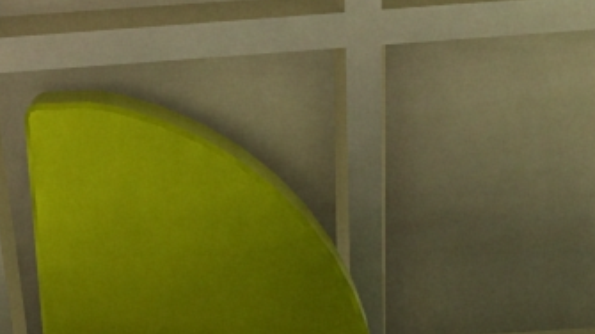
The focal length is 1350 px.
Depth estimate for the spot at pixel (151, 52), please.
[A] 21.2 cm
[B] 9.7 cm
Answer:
B
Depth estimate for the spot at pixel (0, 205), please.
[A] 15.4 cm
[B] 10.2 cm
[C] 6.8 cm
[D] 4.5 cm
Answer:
B
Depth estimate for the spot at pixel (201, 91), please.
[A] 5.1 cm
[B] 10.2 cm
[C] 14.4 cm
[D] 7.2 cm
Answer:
B
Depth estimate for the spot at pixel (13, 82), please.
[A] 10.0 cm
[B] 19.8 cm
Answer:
A
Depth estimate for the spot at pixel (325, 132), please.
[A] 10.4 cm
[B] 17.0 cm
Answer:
A
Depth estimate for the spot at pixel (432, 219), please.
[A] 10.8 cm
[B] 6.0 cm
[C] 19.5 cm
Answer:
A
